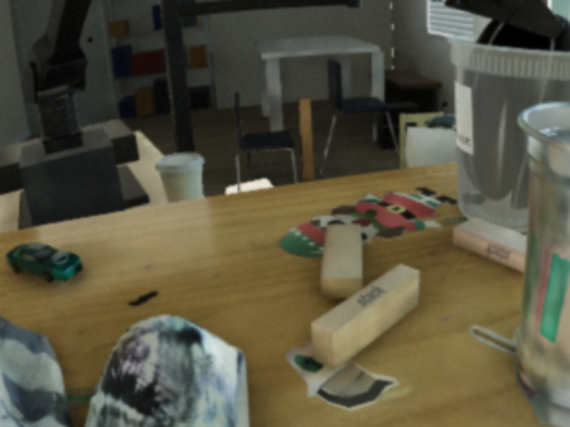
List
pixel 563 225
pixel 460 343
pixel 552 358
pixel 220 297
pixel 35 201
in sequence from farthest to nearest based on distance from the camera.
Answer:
pixel 35 201
pixel 220 297
pixel 460 343
pixel 552 358
pixel 563 225

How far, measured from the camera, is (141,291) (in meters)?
0.330

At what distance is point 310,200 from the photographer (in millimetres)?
451

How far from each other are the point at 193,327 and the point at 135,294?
0.392ft

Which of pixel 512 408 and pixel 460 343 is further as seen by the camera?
pixel 460 343

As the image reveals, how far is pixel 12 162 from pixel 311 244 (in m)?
1.282

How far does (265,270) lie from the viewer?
13.54 inches

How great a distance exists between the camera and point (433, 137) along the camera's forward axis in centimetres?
196.7

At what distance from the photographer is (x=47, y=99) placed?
2.208 ft

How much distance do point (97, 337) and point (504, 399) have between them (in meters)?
0.225

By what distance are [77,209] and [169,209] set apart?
0.317 m

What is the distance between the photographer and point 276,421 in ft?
0.713

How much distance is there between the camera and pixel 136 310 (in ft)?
1.013

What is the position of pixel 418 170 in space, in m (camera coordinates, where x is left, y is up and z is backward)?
(-0.133, 0.044, -0.505)

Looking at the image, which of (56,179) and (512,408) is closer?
(512,408)

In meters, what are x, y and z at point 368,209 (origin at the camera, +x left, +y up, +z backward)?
(-0.070, 0.004, -0.424)

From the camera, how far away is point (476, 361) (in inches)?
9.44

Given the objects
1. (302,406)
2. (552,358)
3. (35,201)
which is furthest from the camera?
(35,201)

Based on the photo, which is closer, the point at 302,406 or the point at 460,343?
the point at 302,406

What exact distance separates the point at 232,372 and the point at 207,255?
6.28 inches

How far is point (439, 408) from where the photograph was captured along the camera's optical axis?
0.703 ft

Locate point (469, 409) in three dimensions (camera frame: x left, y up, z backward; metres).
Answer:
(-0.082, -0.089, -0.211)
